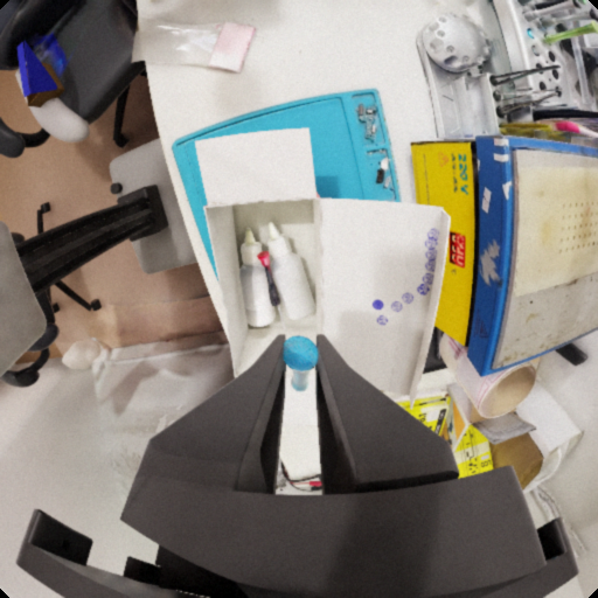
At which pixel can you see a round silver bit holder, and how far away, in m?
(471, 44), 0.171 m

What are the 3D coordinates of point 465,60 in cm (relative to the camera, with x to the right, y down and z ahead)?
(17.0, -24.4, 18.4)

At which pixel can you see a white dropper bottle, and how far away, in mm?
(303, 306), 315 mm

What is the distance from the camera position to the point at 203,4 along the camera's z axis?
18.7cm

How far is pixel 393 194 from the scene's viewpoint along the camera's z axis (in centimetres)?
29.5

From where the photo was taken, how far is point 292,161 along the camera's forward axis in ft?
0.63

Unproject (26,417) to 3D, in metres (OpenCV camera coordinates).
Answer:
(-1.422, 0.618, 0.917)

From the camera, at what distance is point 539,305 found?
0.20 meters

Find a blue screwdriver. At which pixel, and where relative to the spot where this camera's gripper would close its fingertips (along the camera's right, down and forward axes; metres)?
(294,349), offset (-0.002, -0.002, -0.017)

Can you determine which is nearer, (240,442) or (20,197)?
(240,442)

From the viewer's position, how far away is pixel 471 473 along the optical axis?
15.11 inches

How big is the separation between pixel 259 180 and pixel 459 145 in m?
0.18

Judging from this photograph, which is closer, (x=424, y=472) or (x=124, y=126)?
(x=424, y=472)

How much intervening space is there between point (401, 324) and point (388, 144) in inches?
7.58

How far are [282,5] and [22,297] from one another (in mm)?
455

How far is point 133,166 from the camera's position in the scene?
0.80m

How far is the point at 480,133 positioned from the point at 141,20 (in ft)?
1.39

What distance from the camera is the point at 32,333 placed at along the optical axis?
0.25 meters

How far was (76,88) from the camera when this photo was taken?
0.46m

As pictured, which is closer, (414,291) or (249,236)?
(414,291)
